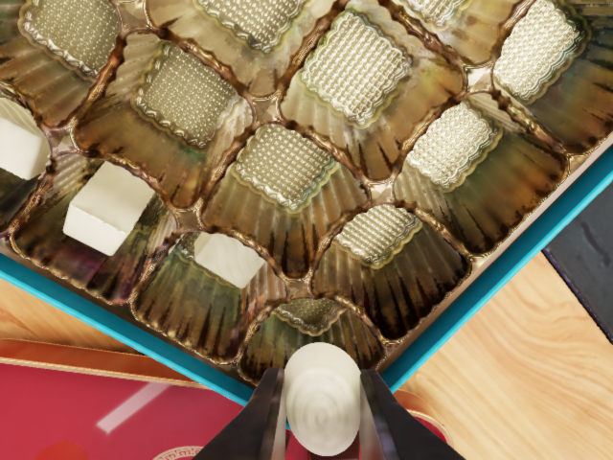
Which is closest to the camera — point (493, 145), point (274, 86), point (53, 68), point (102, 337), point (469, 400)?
point (274, 86)

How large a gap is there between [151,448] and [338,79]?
20.5 cm

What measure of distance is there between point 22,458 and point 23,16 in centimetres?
21.7

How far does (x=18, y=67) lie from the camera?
171 millimetres

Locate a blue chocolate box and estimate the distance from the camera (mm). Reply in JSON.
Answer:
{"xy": [591, 187], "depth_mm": 161}

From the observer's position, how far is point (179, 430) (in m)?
0.27

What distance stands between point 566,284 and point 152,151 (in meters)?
0.20

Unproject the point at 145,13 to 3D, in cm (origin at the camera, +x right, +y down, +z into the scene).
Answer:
(-4.3, -5.7, 14.4)

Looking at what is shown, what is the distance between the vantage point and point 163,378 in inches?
9.26

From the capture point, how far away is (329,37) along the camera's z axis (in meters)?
0.19

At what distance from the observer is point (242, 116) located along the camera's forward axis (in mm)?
181

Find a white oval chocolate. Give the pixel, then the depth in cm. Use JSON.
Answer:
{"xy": [323, 400], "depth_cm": 16.7}

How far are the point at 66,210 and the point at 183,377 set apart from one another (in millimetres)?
88

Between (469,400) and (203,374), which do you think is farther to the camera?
(469,400)

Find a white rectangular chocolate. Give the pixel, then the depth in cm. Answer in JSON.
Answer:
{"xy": [116, 215], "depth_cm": 19.0}

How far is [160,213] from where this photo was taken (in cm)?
21.8

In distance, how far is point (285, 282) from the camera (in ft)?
0.59

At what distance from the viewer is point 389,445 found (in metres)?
0.13

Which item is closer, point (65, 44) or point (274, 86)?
point (274, 86)

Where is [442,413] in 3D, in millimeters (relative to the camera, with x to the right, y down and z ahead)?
(69, 93, 277)
